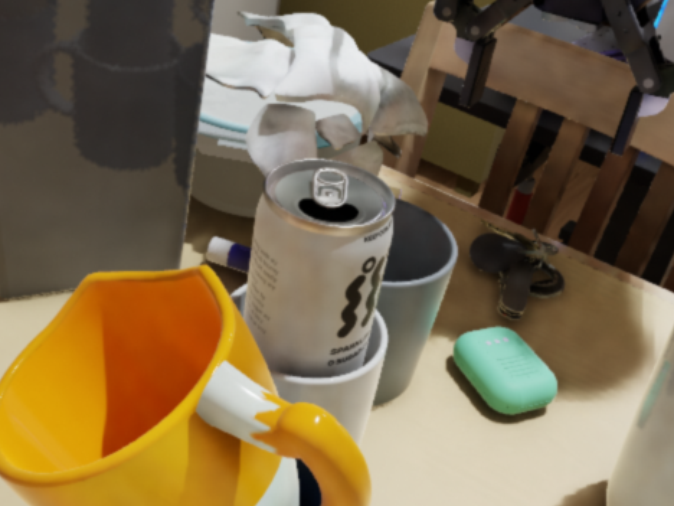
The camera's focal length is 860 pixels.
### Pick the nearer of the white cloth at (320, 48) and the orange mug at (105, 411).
orange mug

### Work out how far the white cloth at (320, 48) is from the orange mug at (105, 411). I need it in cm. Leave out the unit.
30.6

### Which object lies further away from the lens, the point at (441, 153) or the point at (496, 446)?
point at (441, 153)

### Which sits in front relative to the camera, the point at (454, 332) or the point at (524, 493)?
point at (524, 493)

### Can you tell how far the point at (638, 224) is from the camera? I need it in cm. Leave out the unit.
71.2

